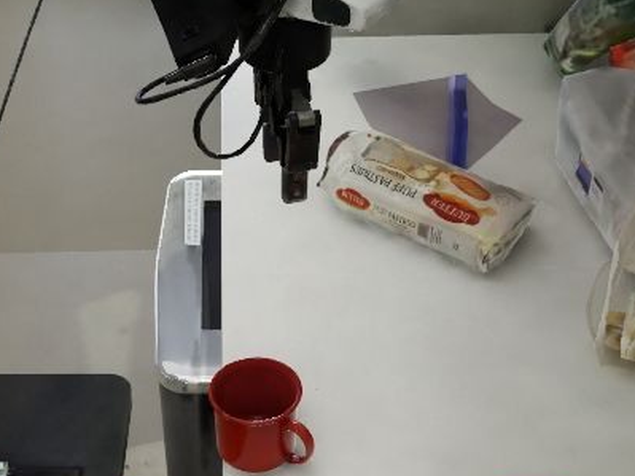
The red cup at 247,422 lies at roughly 4 feet from the camera.
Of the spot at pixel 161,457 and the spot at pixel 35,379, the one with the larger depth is the spot at pixel 161,457.
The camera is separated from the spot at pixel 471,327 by 4 feet.
